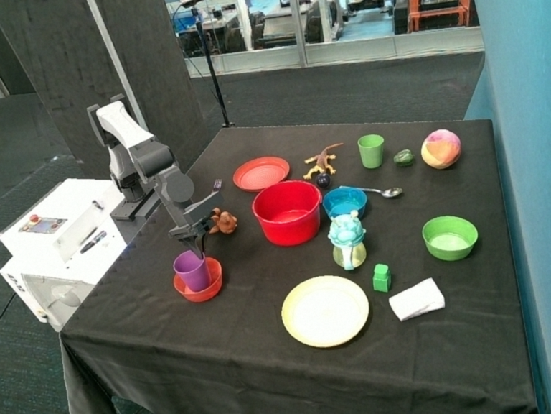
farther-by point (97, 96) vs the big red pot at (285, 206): 108.5 cm
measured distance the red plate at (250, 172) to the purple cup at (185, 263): 48.3 cm
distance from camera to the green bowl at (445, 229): 101.3 cm
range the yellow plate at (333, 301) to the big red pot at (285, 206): 35.5 cm
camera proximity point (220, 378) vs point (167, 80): Point (220, 378)
